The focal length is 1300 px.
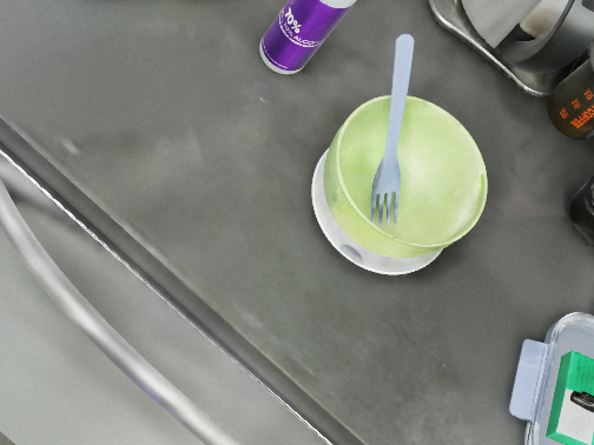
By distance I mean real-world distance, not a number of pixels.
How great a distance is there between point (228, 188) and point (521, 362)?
12.23 inches

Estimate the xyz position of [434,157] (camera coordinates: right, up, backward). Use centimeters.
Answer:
(12.6, 6.0, -119.2)

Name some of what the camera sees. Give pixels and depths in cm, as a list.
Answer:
- purple pump bottle (325, 8): 110.4 cm
- dishwasher door (93, 386): 140.5 cm

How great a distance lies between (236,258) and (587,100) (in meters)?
0.385

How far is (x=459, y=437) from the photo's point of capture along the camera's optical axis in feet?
3.776

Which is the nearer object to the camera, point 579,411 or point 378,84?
point 579,411

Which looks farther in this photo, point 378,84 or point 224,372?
point 378,84

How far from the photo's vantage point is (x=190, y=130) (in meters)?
1.164

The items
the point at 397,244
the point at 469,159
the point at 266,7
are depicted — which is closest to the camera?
the point at 397,244

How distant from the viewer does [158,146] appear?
1148 millimetres

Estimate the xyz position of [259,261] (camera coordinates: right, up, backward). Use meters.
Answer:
(-0.032, -0.034, -1.143)

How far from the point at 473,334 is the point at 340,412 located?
156 millimetres

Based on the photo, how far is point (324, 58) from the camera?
4.069ft

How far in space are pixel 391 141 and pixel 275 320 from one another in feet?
0.614

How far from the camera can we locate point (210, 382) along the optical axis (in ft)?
3.964

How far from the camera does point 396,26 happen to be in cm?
128.3

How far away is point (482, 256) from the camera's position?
122.5 centimetres

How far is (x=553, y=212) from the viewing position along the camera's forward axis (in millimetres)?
1272
